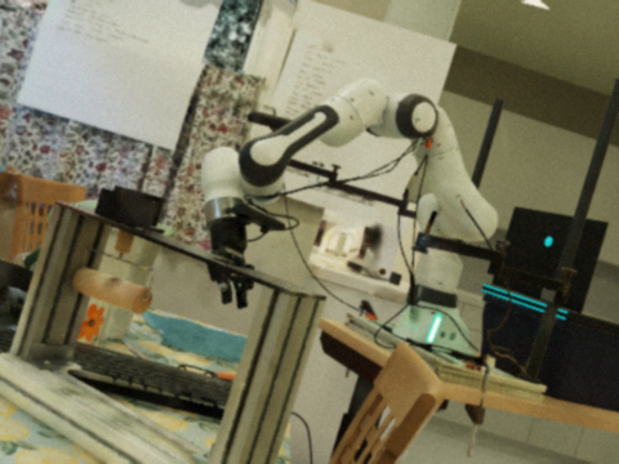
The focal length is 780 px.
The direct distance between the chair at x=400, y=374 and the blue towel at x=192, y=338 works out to two feet.
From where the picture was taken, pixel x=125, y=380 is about four feet away.
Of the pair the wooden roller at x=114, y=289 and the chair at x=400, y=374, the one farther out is the chair.
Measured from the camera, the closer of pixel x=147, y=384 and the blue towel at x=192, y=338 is pixel x=147, y=384.
